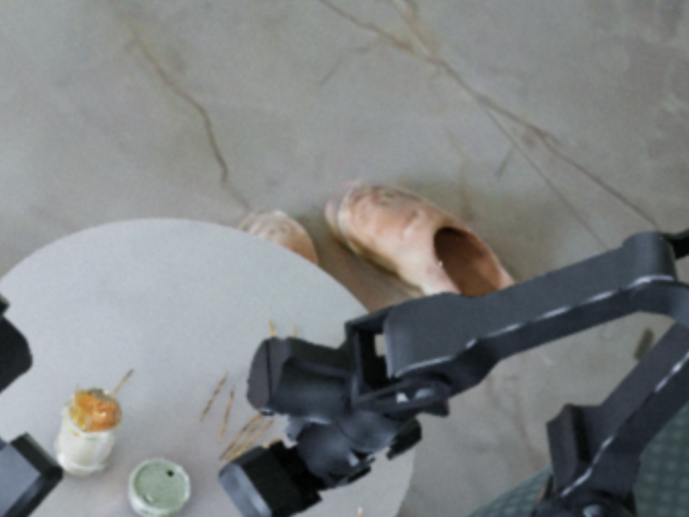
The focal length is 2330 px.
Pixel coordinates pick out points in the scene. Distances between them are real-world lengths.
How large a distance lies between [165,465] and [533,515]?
0.316 meters

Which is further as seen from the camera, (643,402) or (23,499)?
(643,402)

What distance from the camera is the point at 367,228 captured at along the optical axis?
267.2 cm

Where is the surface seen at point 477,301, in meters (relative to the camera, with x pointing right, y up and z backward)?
(0.099, -0.032, -1.737)

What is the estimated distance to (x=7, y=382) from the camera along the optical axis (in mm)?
1652

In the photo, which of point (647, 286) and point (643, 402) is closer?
point (647, 286)

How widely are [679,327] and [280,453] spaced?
335 mm

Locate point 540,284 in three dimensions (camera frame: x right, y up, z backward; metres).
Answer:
(0.145, -0.019, -1.719)

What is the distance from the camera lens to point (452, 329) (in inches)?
68.08

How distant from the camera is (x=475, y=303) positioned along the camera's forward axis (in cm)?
173.6

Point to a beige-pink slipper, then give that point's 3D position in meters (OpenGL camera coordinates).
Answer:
(377, 228), at (0.038, 0.035, -2.666)

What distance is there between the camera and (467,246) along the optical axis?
270.7 cm

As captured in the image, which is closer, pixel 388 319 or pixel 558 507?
pixel 388 319

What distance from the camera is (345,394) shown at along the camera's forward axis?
175.9 cm

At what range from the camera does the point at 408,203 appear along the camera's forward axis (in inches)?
105.65

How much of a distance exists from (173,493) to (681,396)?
437mm

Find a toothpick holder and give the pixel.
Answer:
[94,455]

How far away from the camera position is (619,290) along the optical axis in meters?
1.684

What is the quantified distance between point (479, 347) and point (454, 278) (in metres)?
0.976

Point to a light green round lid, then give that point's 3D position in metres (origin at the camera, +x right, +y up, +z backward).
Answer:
(159, 489), at (-0.154, -0.192, -1.940)
